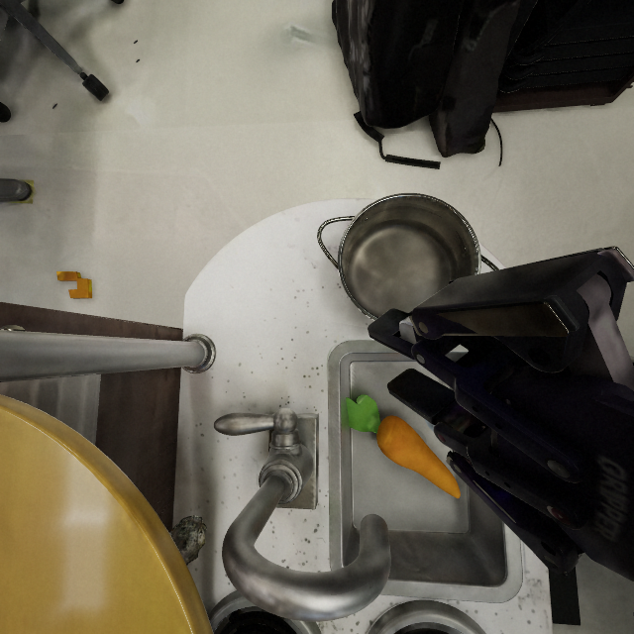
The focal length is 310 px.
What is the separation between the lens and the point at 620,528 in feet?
0.306

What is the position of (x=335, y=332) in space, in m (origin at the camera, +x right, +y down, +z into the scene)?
(0.020, 0.017, 0.351)

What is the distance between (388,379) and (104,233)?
1.079 meters

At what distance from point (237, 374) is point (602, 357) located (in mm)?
327

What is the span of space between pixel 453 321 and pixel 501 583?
34.9 cm

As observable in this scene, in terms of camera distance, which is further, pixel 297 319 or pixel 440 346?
pixel 297 319

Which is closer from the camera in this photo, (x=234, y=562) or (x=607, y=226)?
(x=234, y=562)

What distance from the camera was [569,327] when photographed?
7.4 cm

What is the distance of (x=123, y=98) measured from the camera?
1093 millimetres

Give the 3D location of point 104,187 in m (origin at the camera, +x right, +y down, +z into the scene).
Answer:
(-0.716, -0.436, 1.059)

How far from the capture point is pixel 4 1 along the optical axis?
3.297 ft

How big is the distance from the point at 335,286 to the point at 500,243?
76.3 centimetres

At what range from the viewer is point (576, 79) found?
0.855 meters

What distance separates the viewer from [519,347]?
88 mm

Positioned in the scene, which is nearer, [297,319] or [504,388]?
[504,388]

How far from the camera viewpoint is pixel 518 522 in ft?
0.456

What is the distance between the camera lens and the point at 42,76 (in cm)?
114.1
